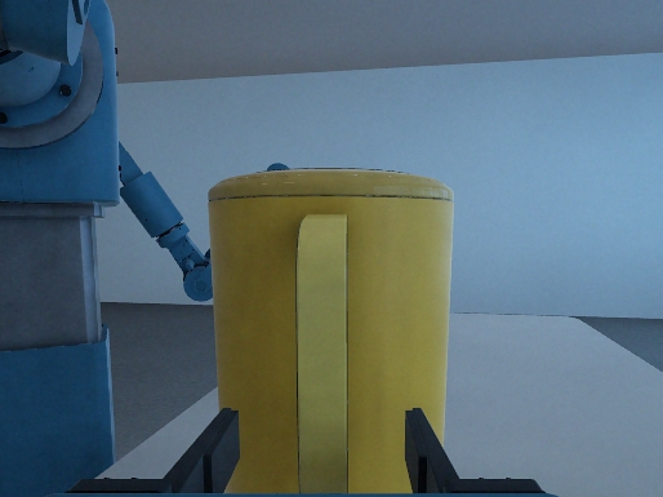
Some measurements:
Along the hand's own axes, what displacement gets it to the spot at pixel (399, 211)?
Right: 3.6 cm / up: 9.7 cm / forward: 3.4 cm
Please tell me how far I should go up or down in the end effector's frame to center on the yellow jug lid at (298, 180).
Up: 11.2 cm
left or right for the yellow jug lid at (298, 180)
Left
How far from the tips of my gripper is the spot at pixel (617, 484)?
Roughly 37.4 cm
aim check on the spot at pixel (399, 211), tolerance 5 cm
No
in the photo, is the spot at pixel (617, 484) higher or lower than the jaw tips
Lower
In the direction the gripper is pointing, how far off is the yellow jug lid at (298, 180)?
Roughly 2.9 cm
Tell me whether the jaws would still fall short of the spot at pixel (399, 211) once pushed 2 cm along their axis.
Yes
